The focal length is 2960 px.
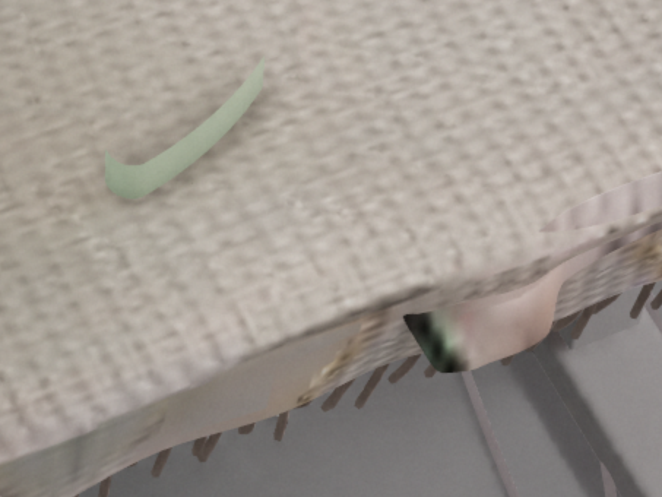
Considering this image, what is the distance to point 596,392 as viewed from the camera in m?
1.774

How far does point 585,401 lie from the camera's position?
177.1cm

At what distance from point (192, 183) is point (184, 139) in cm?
2.6

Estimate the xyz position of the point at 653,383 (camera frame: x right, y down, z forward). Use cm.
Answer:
(19.4, 8.1, 178.1)

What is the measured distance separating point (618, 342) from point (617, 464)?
8.3cm

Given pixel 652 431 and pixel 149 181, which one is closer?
pixel 149 181

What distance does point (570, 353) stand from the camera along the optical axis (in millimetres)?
1789

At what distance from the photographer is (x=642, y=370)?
5.858ft

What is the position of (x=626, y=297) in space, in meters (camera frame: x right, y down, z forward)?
(0.176, 0.029, 1.766)

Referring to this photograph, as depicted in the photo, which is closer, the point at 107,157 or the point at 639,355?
the point at 107,157

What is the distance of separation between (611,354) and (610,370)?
0.012 metres

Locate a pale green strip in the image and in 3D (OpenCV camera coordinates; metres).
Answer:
(173, 158), at (-0.053, -0.030, 1.004)

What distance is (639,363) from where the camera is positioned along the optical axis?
5.867 ft

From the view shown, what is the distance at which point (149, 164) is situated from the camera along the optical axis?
3.266 feet

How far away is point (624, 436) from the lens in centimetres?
175.8

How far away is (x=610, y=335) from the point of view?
1.798m

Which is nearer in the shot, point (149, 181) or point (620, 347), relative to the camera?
point (149, 181)
